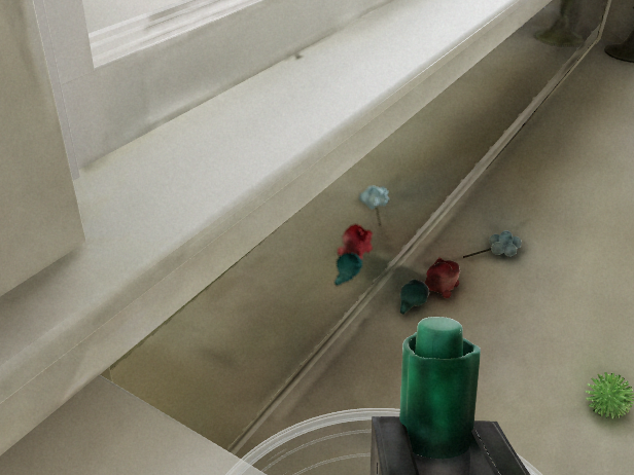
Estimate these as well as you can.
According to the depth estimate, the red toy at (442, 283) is 27.7 inches from the camera.
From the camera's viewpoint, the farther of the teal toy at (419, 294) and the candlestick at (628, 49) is the candlestick.
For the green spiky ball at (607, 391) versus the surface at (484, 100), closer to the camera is the green spiky ball at (607, 391).
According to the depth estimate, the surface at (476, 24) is 21.8 inches from the camera.
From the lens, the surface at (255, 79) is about 17.7 inches away.
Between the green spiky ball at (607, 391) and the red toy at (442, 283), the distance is 7.6 inches.
